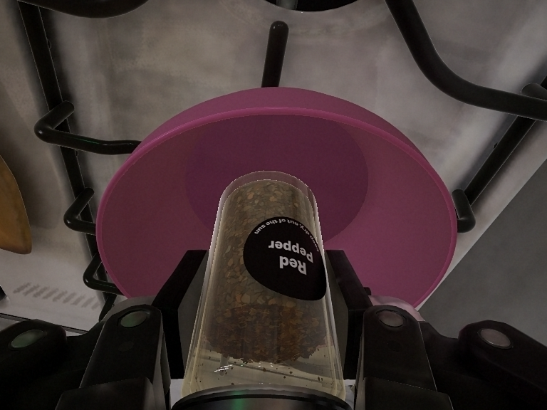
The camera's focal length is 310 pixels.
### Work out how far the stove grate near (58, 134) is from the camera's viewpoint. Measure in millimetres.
141

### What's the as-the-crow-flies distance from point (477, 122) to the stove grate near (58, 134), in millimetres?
201

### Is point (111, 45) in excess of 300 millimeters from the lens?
No

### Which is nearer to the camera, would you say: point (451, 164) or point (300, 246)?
point (300, 246)

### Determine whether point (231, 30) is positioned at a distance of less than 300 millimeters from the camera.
Yes

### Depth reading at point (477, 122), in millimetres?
157

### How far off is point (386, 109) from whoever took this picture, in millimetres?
166

